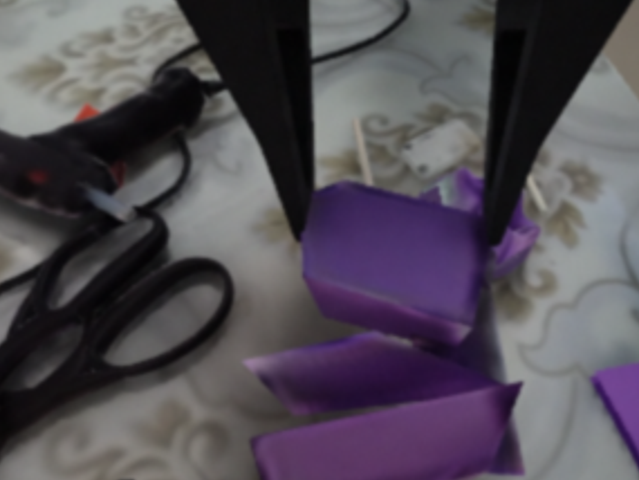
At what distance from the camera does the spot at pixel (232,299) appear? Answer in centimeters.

23.6cm

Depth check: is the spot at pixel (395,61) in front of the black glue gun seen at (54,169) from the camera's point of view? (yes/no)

no

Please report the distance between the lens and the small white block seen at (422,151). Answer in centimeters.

27.7cm

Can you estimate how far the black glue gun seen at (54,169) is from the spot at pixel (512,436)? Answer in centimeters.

24.1cm

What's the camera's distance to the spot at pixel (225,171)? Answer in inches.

11.6in

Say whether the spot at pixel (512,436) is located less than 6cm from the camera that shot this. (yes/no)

no

